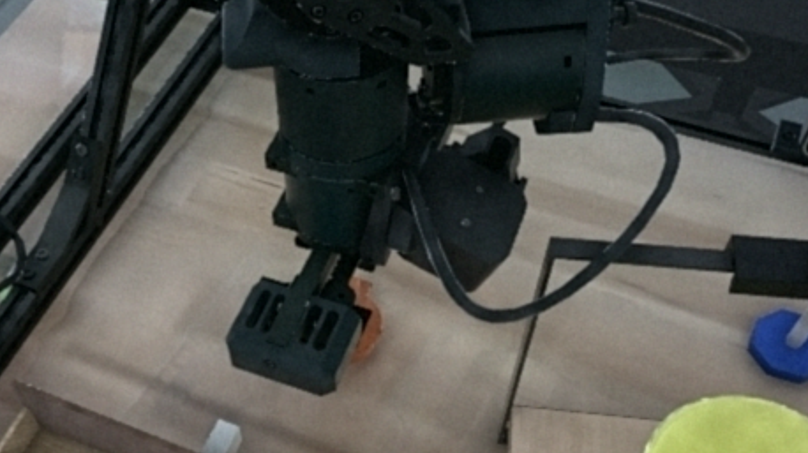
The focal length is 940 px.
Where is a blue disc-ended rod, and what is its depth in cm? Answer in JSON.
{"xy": [773, 342], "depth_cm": 54.2}
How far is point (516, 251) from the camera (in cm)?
60.2
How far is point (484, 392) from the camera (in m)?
0.55
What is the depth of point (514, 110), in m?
0.38
